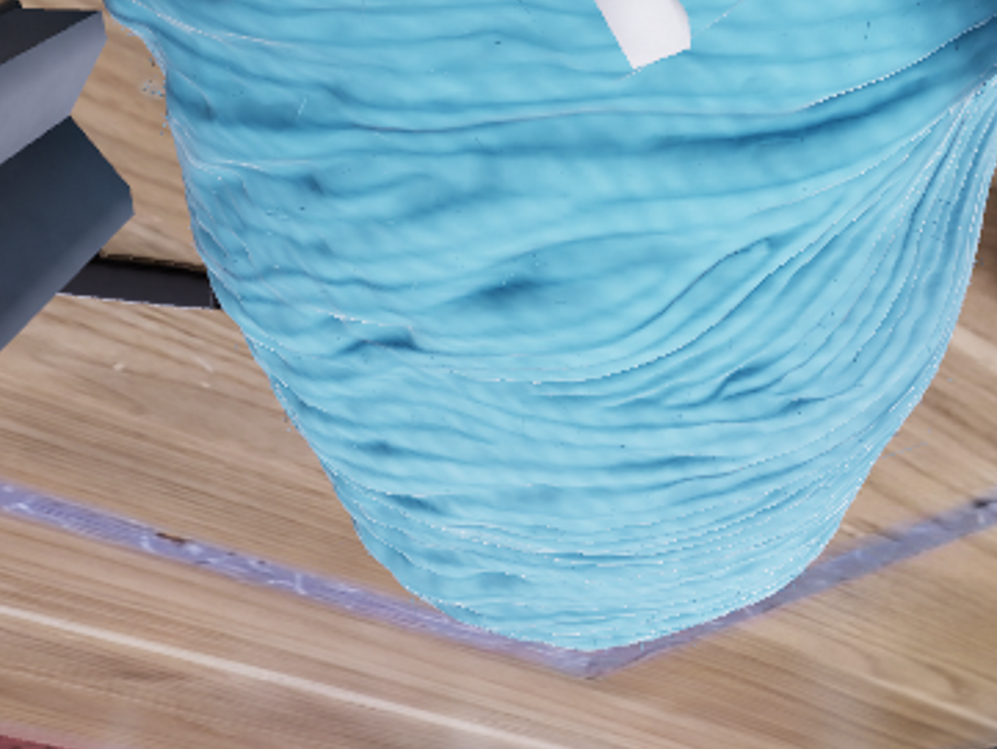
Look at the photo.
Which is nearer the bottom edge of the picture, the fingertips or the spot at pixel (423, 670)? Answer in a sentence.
The spot at pixel (423, 670) is nearer the bottom of the picture than the fingertips.
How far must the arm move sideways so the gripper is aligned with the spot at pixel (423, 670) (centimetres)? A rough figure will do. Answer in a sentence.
The side offset from the fingertips to the spot at pixel (423, 670) works out to 7 centimeters to the left.
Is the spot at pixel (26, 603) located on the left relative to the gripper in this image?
yes
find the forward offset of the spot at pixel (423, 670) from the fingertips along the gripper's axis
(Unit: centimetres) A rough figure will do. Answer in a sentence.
Along the gripper's pointing direction, the spot at pixel (423, 670) lies ahead of the fingertips by 25 centimeters.
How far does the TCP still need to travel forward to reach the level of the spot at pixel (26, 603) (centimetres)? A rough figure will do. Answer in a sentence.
Moving straight along its axis, the tool tip reaches the level of the spot at pixel (26, 603) after 22 centimeters.
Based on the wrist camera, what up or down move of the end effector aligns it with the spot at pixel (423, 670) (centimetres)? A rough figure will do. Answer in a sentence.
The up/down move of the end effector in its own frame that lines it up with the spot at pixel (423, 670) is 32 centimeters down.
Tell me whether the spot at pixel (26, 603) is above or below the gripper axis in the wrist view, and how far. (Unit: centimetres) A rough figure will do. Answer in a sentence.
On the wrist cam picture, the spot at pixel (26, 603) is away from where the fingers aim, vertically, by 26 centimeters down.
